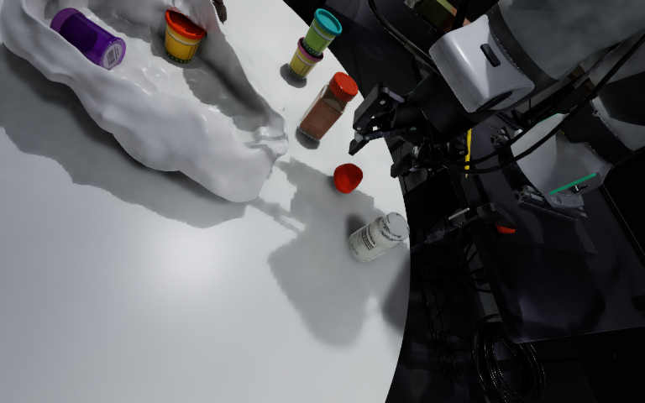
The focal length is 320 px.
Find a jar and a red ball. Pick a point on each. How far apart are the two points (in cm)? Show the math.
Jar: pixel (325, 100), depth ≈ 47.2 cm
Red ball: pixel (353, 175), depth ≈ 47.8 cm
Difference in the image plane ≈ 11.9 cm
Depth difference = 47.8 - 47.2 = 0.6 cm
Straight-line distance = √(difference in the image plane² + depth difference²) = √(11.9² + 0.6²) = 11.9 cm
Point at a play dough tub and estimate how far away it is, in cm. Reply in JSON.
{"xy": [184, 51], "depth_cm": 43.8}
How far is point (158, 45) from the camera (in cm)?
44.6
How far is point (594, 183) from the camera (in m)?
0.623
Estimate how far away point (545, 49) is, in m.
0.247
